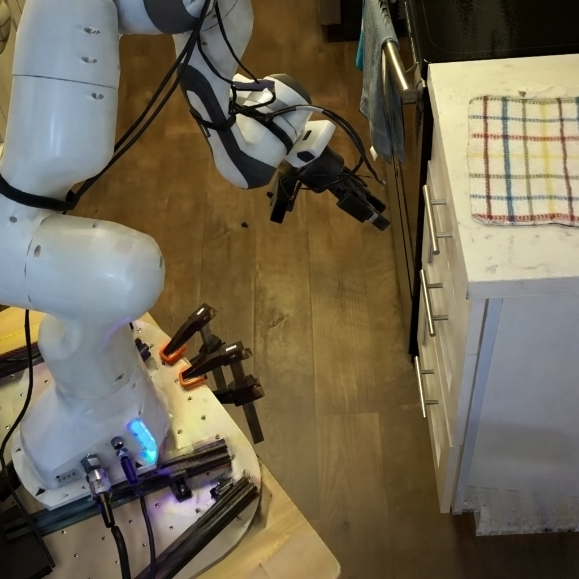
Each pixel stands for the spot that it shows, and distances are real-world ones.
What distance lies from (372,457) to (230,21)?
1215mm

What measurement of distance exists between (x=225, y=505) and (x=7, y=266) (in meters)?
0.441

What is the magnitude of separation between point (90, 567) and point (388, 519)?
3.112 ft

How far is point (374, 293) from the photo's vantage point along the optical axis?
2316mm

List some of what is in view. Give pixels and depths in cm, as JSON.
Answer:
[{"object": "gray towel", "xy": [377, 30], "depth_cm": 165.5}]

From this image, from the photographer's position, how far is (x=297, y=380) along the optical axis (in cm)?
215.9

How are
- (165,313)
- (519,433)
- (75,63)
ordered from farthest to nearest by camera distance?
1. (165,313)
2. (519,433)
3. (75,63)

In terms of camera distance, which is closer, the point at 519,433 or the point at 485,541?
the point at 519,433

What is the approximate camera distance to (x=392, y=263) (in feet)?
7.802

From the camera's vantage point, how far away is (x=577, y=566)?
1.813 metres

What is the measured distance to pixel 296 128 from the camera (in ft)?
4.237

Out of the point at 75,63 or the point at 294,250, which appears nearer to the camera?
the point at 75,63

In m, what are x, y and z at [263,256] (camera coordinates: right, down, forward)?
(-0.075, -0.092, 2.430)

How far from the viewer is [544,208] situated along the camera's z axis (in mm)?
1222

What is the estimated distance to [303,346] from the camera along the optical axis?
222.3 cm

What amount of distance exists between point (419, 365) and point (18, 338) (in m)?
0.865

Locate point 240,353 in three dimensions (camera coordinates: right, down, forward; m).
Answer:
(-0.074, 0.096, 1.278)

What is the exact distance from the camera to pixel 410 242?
194.2 cm
